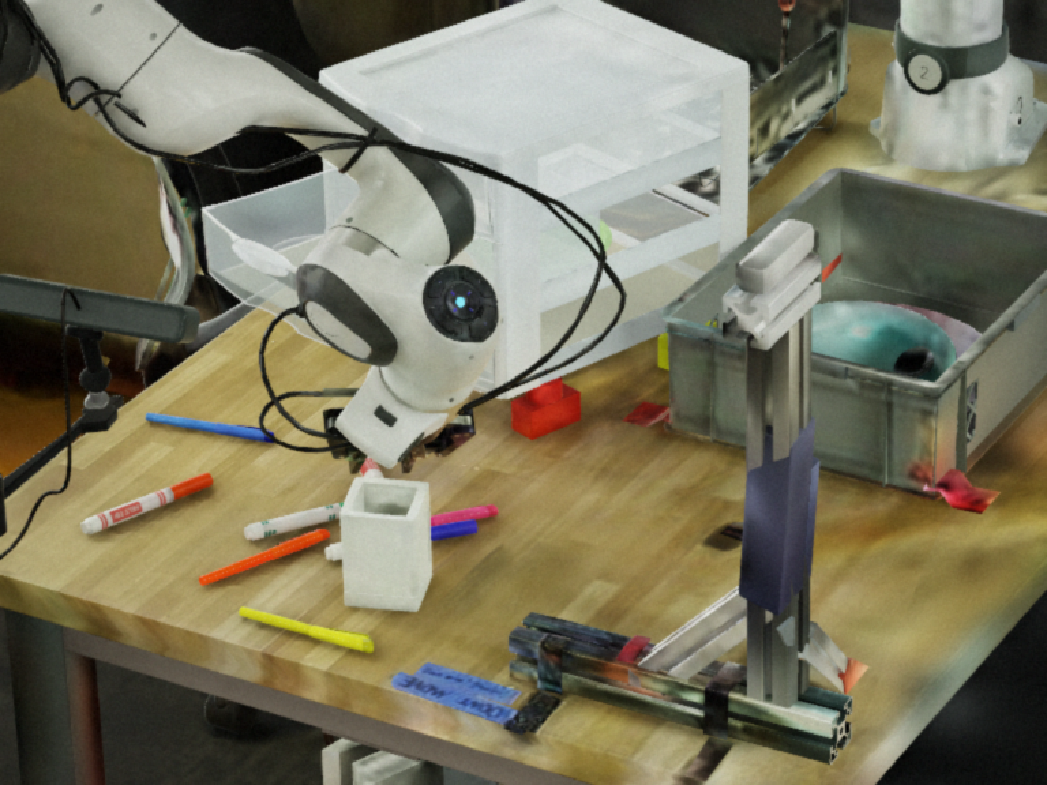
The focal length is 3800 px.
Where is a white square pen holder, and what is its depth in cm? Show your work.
Location: (372, 566)
Edges: (384, 478), (388, 608)
Apparent span = sqrt((388 - 384)**2 + (608 - 478)**2) = 130 px
Actual span ~ 11.6 cm
Distance from the camera = focal length * actual span / apparent span = 3800 * 11.6 / 130 = 339.1 cm
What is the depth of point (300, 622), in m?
3.34
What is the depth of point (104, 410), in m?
3.03
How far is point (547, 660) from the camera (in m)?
3.22
